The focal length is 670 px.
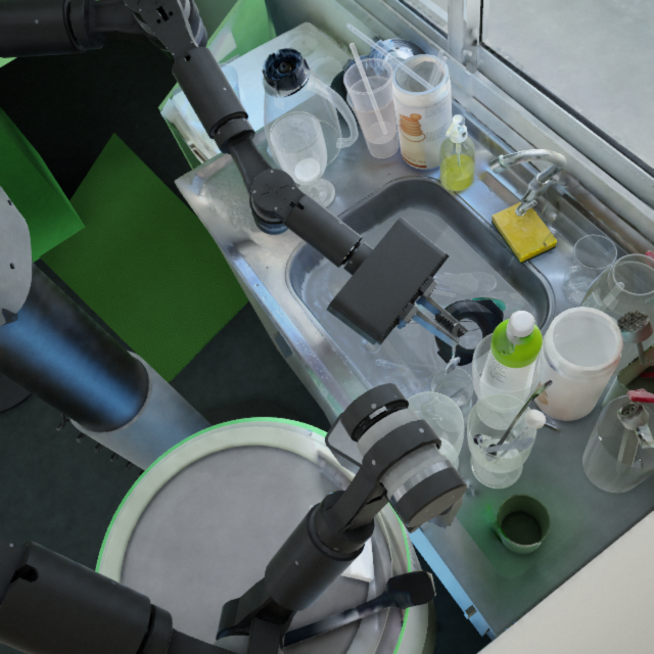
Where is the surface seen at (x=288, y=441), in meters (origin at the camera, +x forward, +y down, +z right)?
(0.908, 0.155, -0.052)

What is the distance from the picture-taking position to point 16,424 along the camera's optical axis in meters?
2.261

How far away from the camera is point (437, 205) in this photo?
133.8cm

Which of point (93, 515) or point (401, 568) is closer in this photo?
point (401, 568)

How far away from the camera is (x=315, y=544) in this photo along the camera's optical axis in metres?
0.589

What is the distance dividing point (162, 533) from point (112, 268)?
5.790ft

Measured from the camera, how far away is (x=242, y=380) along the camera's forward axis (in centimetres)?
218.8

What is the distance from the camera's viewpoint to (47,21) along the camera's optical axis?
3.140 ft

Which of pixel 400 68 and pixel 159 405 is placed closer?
pixel 400 68

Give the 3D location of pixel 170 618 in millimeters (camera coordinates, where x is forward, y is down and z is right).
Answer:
(643, 280, -150)

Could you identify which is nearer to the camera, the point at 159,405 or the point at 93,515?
the point at 159,405

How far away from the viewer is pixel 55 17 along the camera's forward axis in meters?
0.954

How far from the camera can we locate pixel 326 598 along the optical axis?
812 millimetres

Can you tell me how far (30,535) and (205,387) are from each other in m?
0.697

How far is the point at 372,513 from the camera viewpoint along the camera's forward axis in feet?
1.894

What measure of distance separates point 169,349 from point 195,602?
1513 mm

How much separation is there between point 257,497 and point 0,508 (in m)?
1.608

